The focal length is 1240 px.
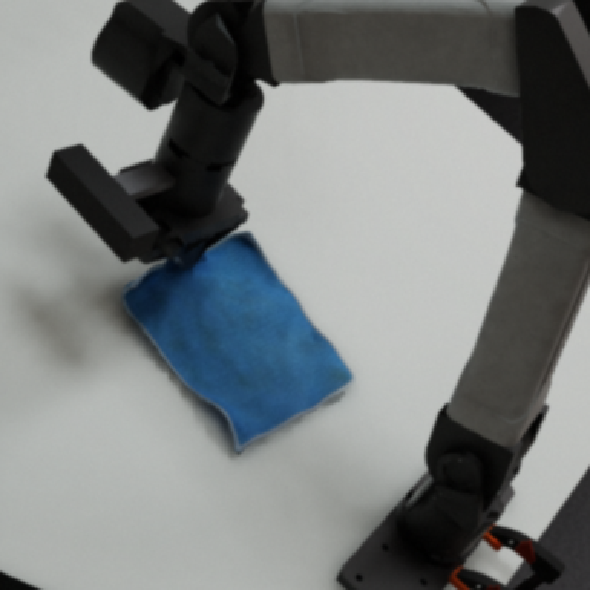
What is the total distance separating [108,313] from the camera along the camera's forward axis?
0.997 metres

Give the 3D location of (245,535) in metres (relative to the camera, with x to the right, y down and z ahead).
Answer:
(-0.037, 0.179, 0.915)

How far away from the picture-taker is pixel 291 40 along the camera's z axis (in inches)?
31.71

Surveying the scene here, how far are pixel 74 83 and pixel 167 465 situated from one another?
1.330ft

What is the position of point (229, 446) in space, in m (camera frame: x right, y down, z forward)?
(-0.051, 0.118, 0.962)

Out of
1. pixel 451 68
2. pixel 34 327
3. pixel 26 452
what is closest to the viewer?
pixel 451 68

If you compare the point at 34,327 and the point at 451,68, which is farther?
the point at 34,327

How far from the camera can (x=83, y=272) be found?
3.325 feet

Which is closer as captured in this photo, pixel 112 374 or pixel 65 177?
pixel 65 177

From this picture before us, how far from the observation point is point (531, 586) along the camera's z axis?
99.3 centimetres

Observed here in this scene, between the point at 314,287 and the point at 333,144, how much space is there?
206 mm

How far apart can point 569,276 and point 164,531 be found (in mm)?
341

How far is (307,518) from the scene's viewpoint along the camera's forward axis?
949 mm

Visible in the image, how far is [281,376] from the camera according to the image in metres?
1.026

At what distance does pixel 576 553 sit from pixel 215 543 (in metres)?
1.357

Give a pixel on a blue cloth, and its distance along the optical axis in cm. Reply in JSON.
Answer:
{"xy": [239, 371], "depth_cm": 101.0}

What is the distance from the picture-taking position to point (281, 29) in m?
0.804

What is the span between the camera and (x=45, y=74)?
114.5 centimetres
